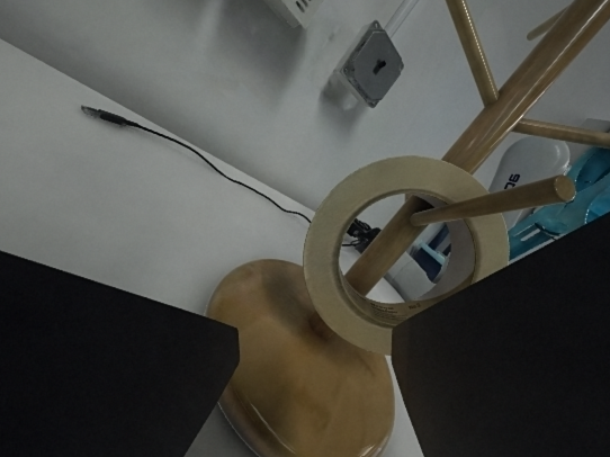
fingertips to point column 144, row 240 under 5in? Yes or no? No.
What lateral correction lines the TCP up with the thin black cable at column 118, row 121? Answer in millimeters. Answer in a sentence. The left/right displacement of the thin black cable at column 118, row 121 relative to the tool tip is 261mm to the left.
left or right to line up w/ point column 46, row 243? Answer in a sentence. Point column 46, row 243 lies to the gripper's left.
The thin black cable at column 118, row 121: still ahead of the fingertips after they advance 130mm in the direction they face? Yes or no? Yes.
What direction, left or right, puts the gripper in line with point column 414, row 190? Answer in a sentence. To reach point column 414, row 190, the hand has to go right.
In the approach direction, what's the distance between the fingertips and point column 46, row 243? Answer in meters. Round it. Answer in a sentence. The fingertips would come level with point column 46, row 243 after a forward move of 0.05m.
